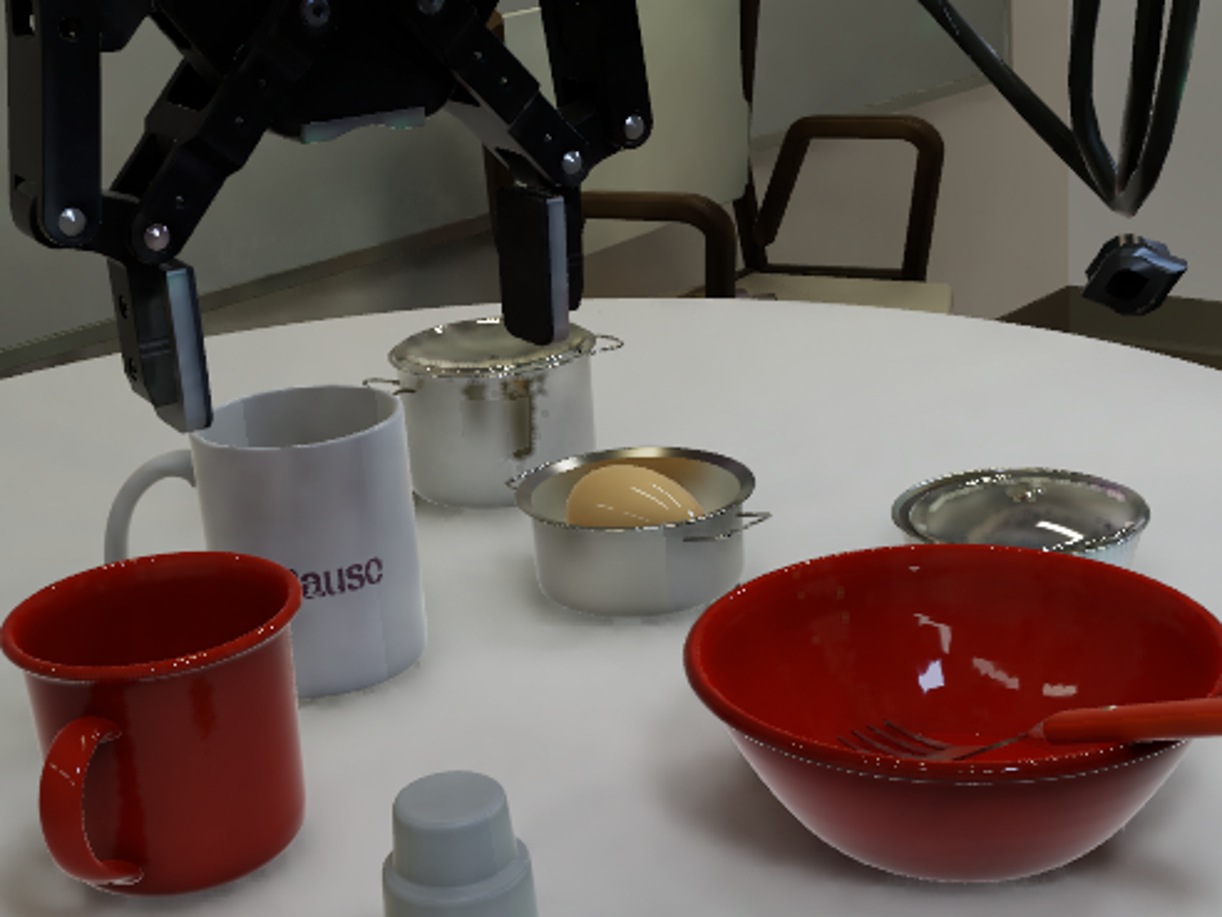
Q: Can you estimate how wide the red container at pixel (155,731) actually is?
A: About 79mm.
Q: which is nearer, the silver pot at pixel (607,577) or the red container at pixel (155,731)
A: The red container.
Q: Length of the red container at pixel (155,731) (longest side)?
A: About 113mm.
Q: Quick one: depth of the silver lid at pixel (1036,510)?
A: About 722mm.
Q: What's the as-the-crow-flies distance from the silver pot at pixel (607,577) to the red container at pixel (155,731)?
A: About 234mm.
